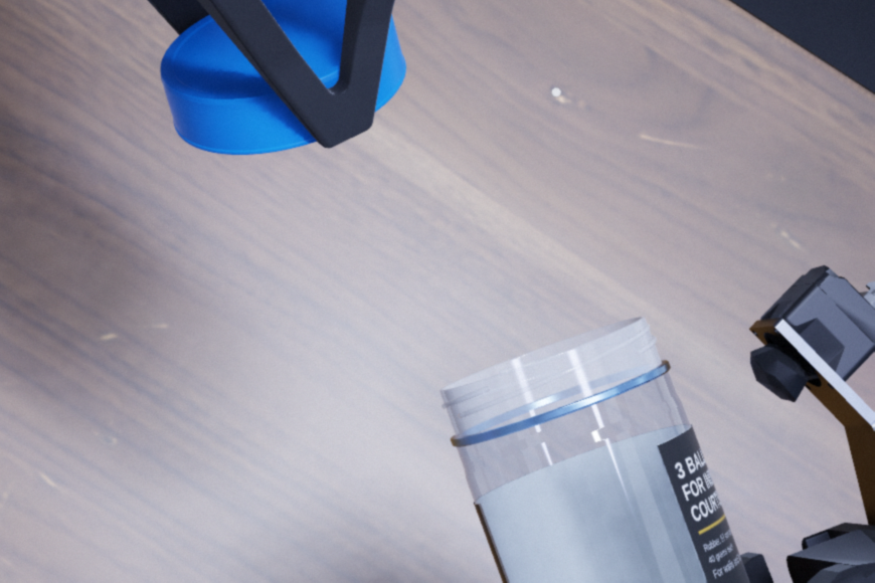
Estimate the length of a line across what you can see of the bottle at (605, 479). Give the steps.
Actual span ≈ 6.2 cm
Edges: (481, 525), (699, 445)
Apparent span = √((699 - 481)² + (525 - 445)²) = 232 px
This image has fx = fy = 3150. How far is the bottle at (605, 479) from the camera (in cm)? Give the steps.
Distance from the camera = focal length · actual span / apparent span = 3150 · 6.2 / 232 = 84.2 cm
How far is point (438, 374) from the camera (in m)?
1.069
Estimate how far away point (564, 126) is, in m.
1.094
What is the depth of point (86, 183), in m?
1.085
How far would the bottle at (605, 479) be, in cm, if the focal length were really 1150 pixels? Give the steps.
Distance from the camera = focal length · actual span / apparent span = 1150 · 6.2 / 232 = 30.7 cm
